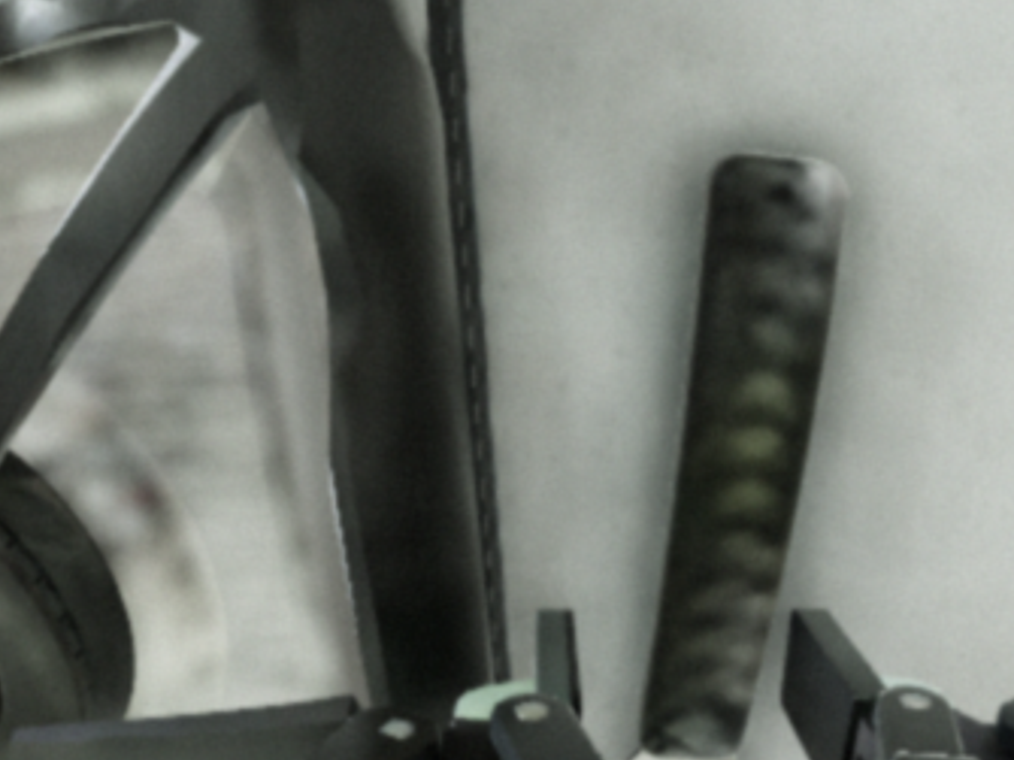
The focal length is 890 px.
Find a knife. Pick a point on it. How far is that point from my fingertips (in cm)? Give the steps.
Where the fingertips would meet: at (678, 652), depth: about 17.0 cm
Knife: at (737, 352), depth: about 14.3 cm
Forward = object depth - fingertip depth = 14.3 - 17.0 = -2.7 cm
Right of the fingertips: about 0.5 cm
Down from the fingertips: about -5.5 cm
Total distance = sqrt(forward^2 + right^2 + down^2) = sqrt((-2.7)^2 + 0.5^2 + (-5.5)^2) = 6.1 cm
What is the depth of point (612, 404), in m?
0.165
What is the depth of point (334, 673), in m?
0.221
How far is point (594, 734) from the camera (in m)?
0.199
